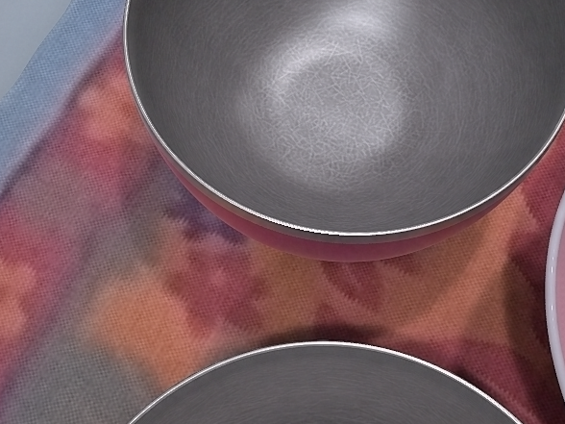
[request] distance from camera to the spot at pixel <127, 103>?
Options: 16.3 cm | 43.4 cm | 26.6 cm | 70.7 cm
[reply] 26.6 cm
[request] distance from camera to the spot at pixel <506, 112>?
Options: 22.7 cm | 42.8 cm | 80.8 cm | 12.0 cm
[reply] 22.7 cm
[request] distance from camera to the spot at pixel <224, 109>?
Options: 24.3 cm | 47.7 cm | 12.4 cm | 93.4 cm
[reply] 24.3 cm
